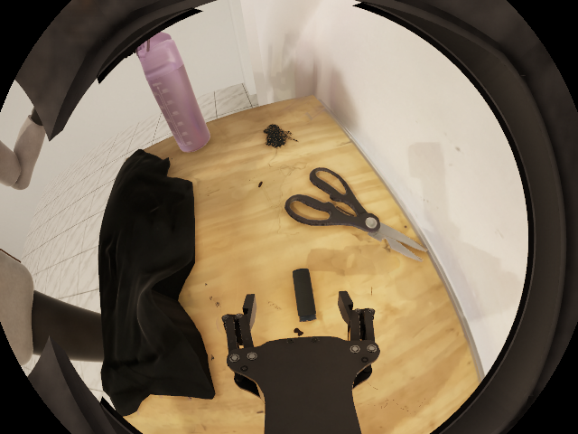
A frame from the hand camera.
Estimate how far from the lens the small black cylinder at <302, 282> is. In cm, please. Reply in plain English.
The estimated depth of the small black cylinder at <302, 282> from the camera is 22.4 centimetres.
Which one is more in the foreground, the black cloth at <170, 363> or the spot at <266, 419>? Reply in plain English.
Measured from the camera, the closer of the black cloth at <170, 363> and the spot at <266, 419> is the spot at <266, 419>.
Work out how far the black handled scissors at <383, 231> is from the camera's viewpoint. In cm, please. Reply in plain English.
Measured from the camera, the black handled scissors at <383, 231> is 26.6 centimetres away.
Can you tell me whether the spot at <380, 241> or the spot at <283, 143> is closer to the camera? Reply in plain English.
In this photo, of the spot at <380, 241> and the spot at <283, 143>, the one closer to the camera is the spot at <380, 241>.
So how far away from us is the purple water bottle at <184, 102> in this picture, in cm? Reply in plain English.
The purple water bottle at <184, 102> is at a depth of 29.5 centimetres.
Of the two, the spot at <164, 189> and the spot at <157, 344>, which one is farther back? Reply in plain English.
Of the pair the spot at <164, 189> and the spot at <157, 344>, the one farther out is the spot at <164, 189>.
